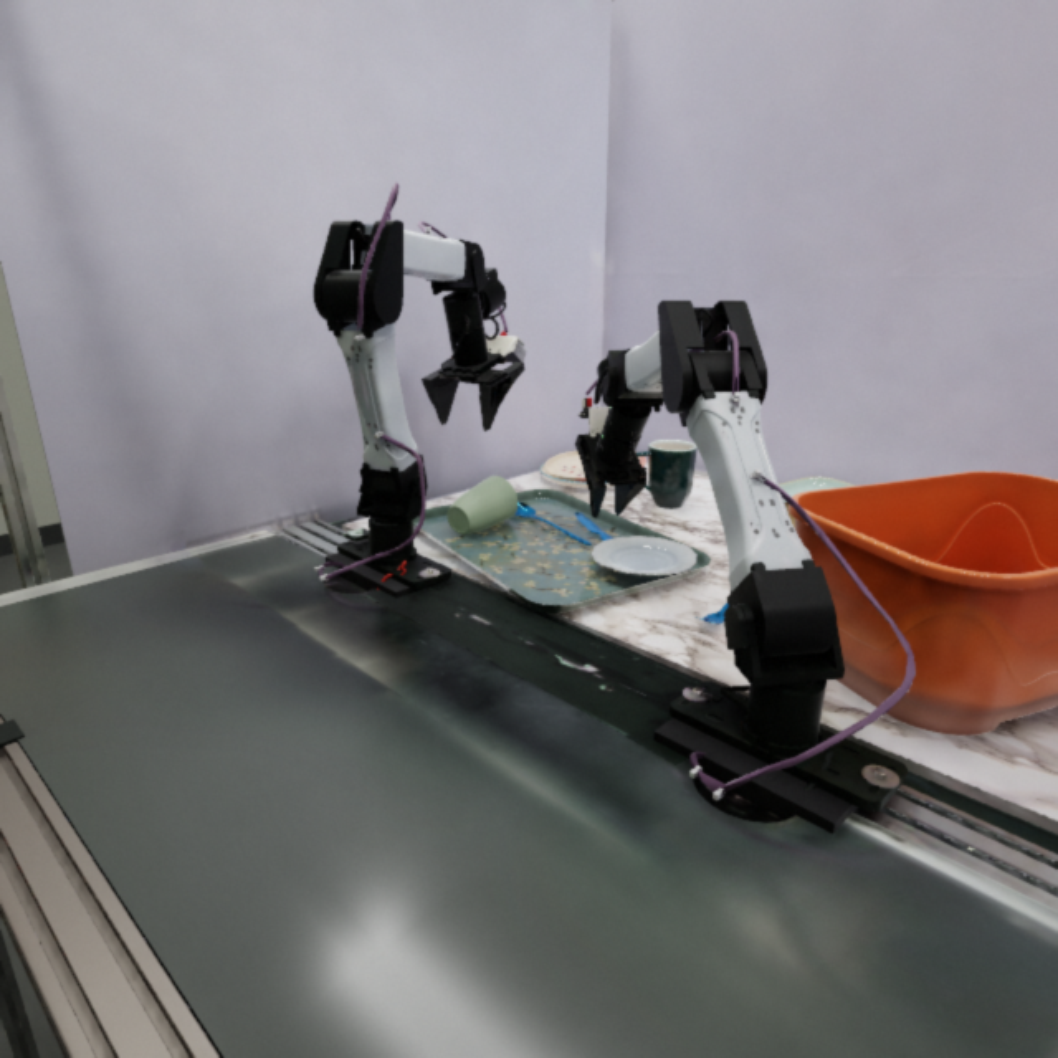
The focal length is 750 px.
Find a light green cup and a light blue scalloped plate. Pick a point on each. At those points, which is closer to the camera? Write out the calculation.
Light green cup: at (503, 498), depth: about 122.8 cm
Light blue scalloped plate: at (652, 552), depth: about 111.2 cm
Compare the depths: 111.2 < 122.8
Closer: light blue scalloped plate
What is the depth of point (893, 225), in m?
1.242
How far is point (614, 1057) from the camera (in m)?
0.422
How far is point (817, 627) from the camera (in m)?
0.633
